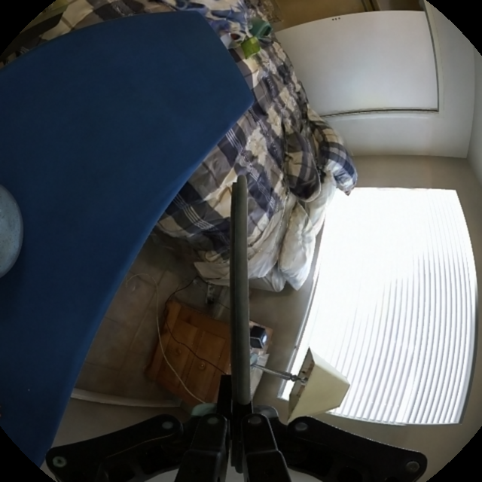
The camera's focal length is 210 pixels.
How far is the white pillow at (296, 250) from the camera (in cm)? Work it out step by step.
Real size ≈ 42.1 cm
Edge pixels: (289, 283), (305, 212)
Size in the image = √((305 - 289)² + (283 - 212)²) = 73 px
Distance = focal length · real size / size in the image = 210 · 42.1 / 73 = 121.1 cm
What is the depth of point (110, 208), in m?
0.229
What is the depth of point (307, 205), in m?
1.280
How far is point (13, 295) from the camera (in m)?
0.123
